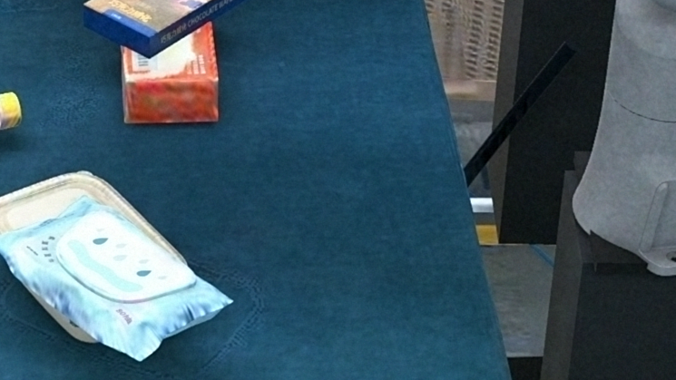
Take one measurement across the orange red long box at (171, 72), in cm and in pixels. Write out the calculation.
Real span ≈ 9.2 cm
Endpoints: (121, 74), (216, 71)
Span in pixels = √((216 − 121)² + (74 − 71)²) = 95 px
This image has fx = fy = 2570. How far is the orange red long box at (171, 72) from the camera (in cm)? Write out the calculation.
Distance = focal length × real span / span in pixels = 2570 × 9.2 / 95 = 248.9 cm
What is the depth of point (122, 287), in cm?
214.3
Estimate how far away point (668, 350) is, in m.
2.383
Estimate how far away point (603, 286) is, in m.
2.341
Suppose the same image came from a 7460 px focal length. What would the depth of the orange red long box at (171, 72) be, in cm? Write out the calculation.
Distance = focal length × real span / span in pixels = 7460 × 9.2 / 95 = 722.4 cm
